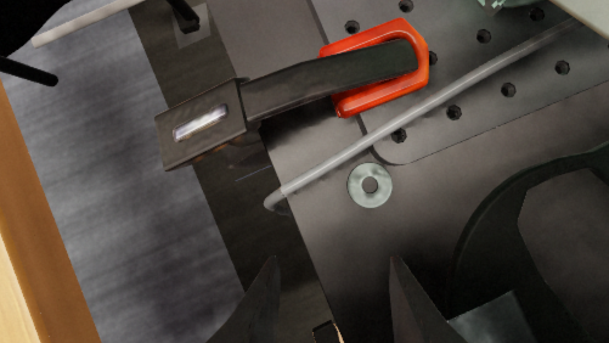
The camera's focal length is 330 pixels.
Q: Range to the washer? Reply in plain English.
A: The range from the camera to the washer is 5.8 inches.
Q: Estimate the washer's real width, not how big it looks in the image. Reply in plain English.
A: To grasp the washer, the gripper must open about 0.8 inches.
